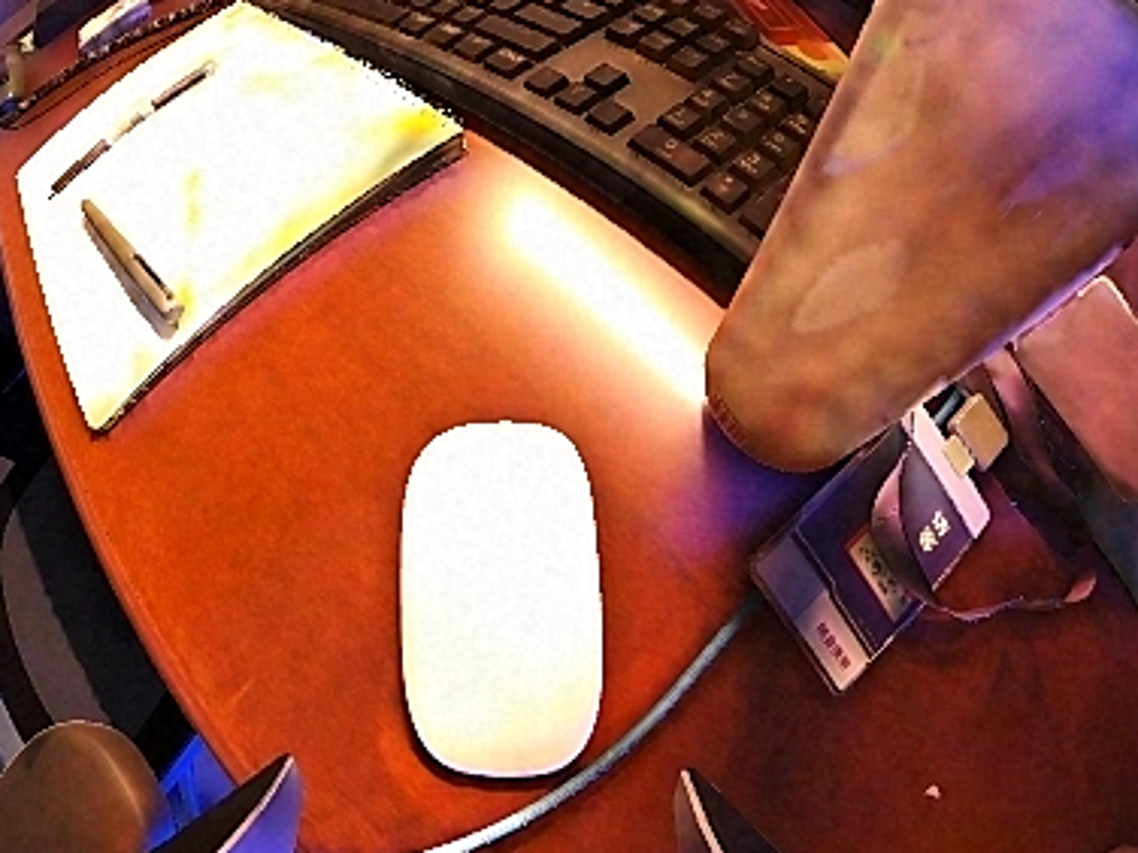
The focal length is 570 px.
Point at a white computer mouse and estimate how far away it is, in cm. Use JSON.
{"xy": [479, 712], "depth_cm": 15.8}
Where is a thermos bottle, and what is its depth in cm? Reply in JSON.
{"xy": [879, 243], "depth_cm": 8.2}
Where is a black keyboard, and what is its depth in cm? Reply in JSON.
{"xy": [679, 71], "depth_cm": 19.9}
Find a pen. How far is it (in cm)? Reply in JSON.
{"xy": [152, 285], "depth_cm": 19.6}
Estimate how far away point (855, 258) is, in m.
0.09
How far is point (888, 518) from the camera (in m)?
0.17
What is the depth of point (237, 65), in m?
0.25
